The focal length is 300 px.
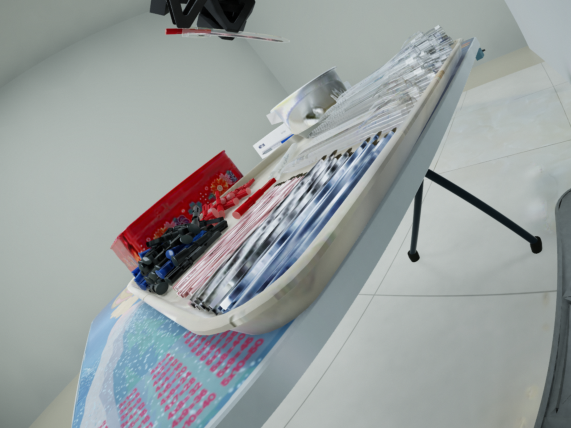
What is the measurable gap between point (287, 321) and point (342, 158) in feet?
0.370

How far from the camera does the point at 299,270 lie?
0.233 feet

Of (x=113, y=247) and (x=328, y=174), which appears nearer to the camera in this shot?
(x=328, y=174)

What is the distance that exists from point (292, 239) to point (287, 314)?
0.118 ft

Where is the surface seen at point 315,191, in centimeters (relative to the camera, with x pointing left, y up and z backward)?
(-1.6, 1.2, -15.3)

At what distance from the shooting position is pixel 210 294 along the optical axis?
10.9 centimetres

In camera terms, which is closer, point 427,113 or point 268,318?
point 268,318

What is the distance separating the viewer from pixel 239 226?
0.201 metres

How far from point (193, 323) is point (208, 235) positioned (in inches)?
5.92

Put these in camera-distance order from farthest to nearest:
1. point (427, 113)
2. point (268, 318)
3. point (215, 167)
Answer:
point (215, 167)
point (427, 113)
point (268, 318)

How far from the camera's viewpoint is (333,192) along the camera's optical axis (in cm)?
12.9

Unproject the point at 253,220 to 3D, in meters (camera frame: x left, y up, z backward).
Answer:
(0.020, -0.004, -0.189)

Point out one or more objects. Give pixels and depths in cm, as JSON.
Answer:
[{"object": "red push button", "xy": [253, 198], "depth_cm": 24.9}, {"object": "black push button", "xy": [177, 271], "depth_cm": 19.9}, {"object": "clear pen barrel", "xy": [373, 127], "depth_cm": 17.6}]

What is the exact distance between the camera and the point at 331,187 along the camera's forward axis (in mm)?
134

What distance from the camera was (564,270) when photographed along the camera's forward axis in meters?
0.211

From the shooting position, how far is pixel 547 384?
14.6 cm

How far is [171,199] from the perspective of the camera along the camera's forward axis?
0.330 metres
